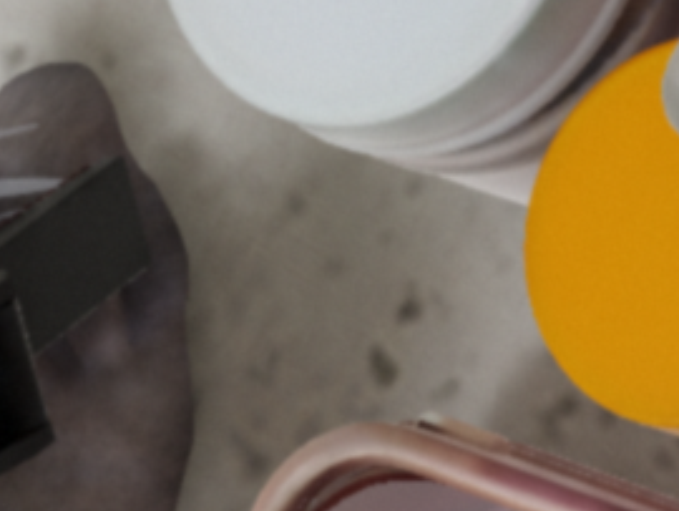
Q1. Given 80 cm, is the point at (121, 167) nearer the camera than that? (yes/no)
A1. No.

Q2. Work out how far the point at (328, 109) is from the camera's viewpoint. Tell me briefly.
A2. About 109.2 cm from the camera.

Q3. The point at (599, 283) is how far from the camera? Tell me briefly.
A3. Maybe 105.4 cm.

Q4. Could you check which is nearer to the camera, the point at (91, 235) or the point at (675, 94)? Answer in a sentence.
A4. It's the point at (675, 94).

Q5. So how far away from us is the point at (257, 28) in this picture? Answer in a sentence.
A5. It's 110.3 cm away.

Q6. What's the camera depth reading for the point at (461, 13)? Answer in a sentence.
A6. That's 108.0 cm.

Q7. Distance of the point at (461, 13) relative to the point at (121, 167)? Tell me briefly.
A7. Roughly 16.5 cm in a straight line.

